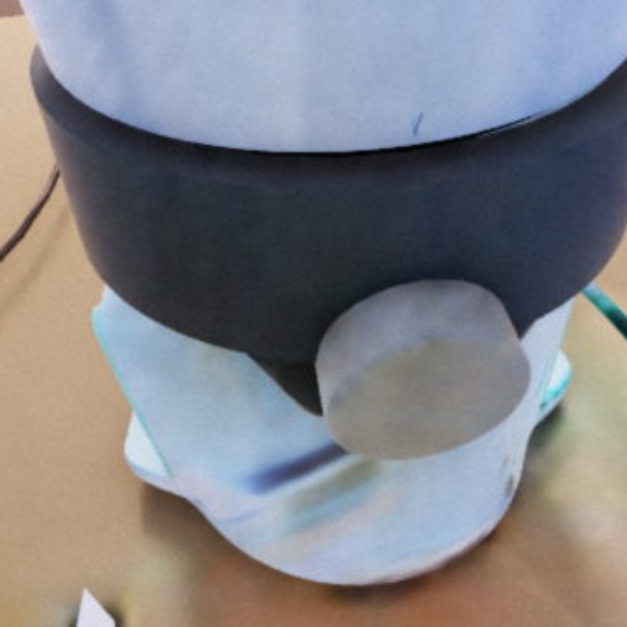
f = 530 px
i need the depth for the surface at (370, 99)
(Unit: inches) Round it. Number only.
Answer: 3
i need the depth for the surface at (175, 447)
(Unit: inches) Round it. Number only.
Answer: 6
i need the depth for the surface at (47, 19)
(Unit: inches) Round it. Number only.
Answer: 3
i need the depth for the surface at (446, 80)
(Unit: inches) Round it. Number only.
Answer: 3
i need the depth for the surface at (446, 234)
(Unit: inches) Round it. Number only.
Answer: 3
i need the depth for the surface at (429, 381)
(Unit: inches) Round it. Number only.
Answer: 3
